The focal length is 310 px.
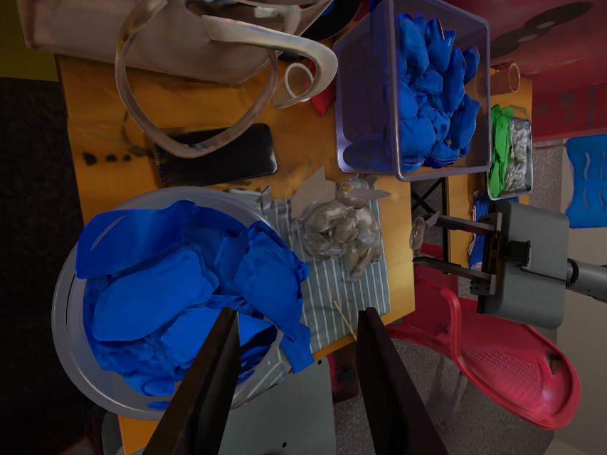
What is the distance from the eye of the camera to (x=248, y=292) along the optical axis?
0.371 meters

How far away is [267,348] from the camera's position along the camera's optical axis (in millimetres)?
372

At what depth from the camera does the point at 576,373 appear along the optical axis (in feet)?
3.359

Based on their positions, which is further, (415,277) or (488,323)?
(488,323)

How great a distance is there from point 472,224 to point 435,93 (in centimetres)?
25.9

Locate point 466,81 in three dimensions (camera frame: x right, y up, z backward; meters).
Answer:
(0.301, 0.270, -0.571)

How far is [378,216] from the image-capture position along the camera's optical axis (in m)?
0.623

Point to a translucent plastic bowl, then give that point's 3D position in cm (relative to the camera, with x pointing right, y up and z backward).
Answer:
(96,380), at (-18.5, -13.7, -27.4)

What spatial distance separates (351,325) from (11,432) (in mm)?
815

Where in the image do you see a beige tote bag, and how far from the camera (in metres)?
(245, 43), 0.203 metres

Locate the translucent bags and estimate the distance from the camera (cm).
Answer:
(341, 233), 49.8 cm

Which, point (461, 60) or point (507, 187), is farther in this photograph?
point (507, 187)

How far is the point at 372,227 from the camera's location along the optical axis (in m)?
0.560

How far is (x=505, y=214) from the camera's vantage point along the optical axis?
409 millimetres

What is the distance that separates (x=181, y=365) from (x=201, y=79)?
1.155 ft

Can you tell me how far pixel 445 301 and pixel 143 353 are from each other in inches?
47.82

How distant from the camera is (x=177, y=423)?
0.256 feet

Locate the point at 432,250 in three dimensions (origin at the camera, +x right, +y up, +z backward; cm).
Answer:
(58.0, -10.6, -138.9)

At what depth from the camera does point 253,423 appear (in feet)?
2.218

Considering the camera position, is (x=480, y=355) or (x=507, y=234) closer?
(x=507, y=234)
